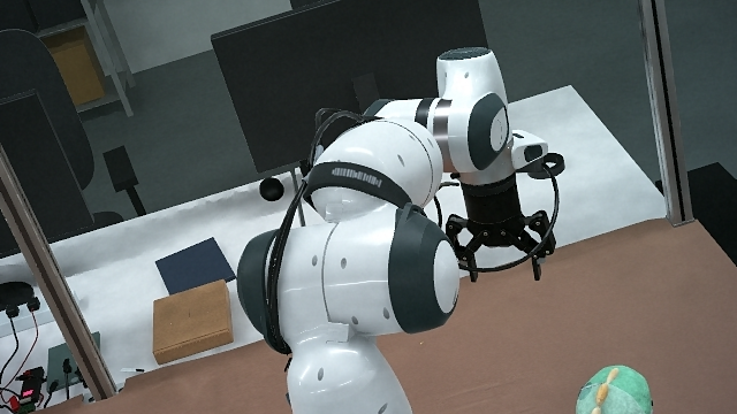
Q: The spot at pixel <42, 362>: less than 4 m from camera? Reply YES or NO.
A: YES
Q: What's the spatial distance between the carton at <175, 327> and the spot at pixel <48, 179>?
A: 0.5 m
Q: What is the depth value of the carton at <175, 327>?
A: 2.3 m
Q: hey which is further back, the spot at pixel <479, 229> or the spot at pixel <618, 285>
A: The spot at pixel <618, 285>
Q: I'm trying to tell which is farther from the camera, the spot at pixel <592, 248> or the spot at pixel <106, 278>.
A: The spot at pixel <106, 278>
Q: How far away from the viewer does the spot at pixel <157, 303> sit?
A: 2.4 m
Q: does the camera sit more than 1.3 m from the spot at pixel <48, 179>
Reply YES or NO.
A: YES
